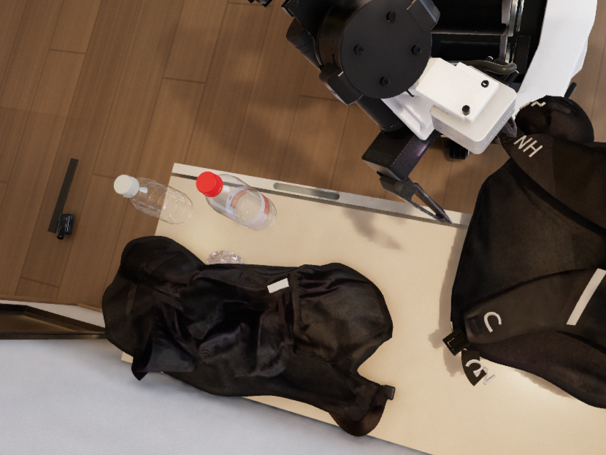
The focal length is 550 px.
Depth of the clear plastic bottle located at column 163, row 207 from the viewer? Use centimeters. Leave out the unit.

89.4

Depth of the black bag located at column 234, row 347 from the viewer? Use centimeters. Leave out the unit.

80.2

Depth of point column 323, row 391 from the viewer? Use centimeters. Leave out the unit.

81.1

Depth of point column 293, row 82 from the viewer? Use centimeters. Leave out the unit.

170.6

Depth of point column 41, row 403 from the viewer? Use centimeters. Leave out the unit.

61.5

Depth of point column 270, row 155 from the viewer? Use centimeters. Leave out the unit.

168.1

